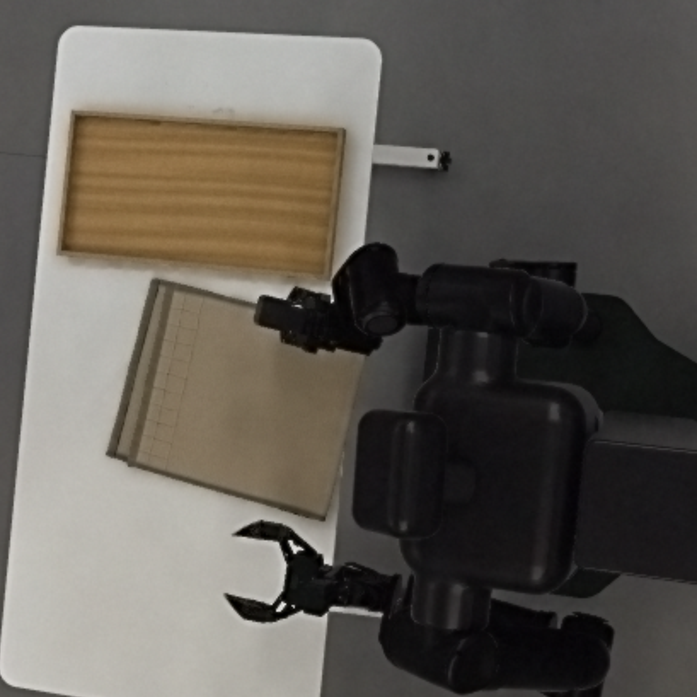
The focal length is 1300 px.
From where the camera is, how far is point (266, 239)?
2.256 m

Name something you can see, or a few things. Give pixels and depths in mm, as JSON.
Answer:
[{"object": "beige towel", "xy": [191, 418], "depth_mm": 2276}, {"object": "wooden tray", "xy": [215, 200], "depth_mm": 2276}]

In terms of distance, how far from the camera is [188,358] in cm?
228.1

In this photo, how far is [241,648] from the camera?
226.1 centimetres

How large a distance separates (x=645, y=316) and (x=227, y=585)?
117.2 centimetres

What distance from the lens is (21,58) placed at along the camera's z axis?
10.610 feet

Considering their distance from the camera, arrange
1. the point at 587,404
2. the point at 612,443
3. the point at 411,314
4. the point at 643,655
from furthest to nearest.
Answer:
the point at 643,655 > the point at 411,314 > the point at 587,404 > the point at 612,443

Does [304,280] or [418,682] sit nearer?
[304,280]

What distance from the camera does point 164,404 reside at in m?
2.289

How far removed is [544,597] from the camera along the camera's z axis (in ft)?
9.617

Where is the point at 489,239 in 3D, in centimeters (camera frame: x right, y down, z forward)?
(32.2, -24.9, 296.9)

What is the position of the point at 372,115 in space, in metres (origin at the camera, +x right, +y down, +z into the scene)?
(0.041, -0.400, 2.228)

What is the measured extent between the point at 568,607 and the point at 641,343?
68.8 centimetres

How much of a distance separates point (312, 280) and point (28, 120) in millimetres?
1306

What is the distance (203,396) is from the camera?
7.460 ft

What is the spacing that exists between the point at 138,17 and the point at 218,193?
1076mm

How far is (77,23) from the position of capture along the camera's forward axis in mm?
3201

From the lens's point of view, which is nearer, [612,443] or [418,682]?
[612,443]
